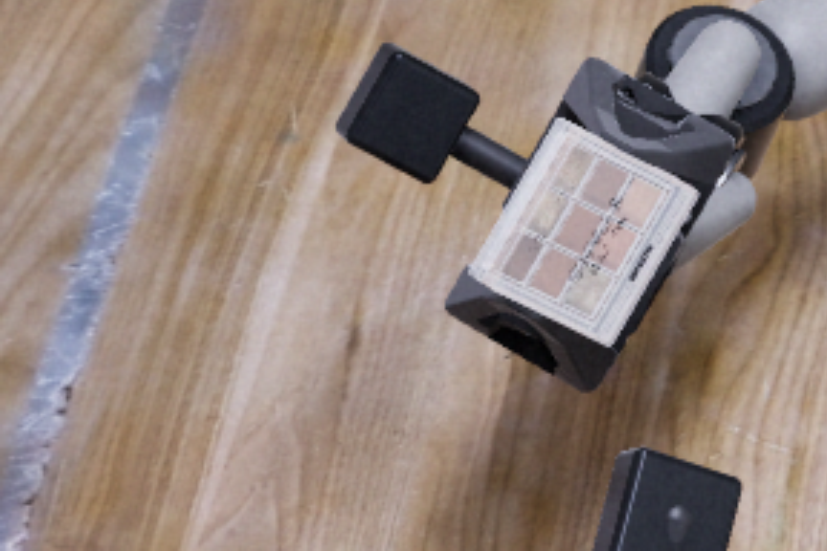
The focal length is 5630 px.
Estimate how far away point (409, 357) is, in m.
2.407
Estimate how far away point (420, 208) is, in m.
2.513
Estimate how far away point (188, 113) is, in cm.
258.8
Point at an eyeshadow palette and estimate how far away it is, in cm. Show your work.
Position in the image: (584, 190)
Edge pixels: (538, 312), (626, 155)
Apparent size = √((626 - 538)² + (312 - 155)²) = 180 px
Real size ≈ 6.7 cm
Depth = focal length × real size / apparent size = 5630 × 6.7 / 180 = 209.6 cm
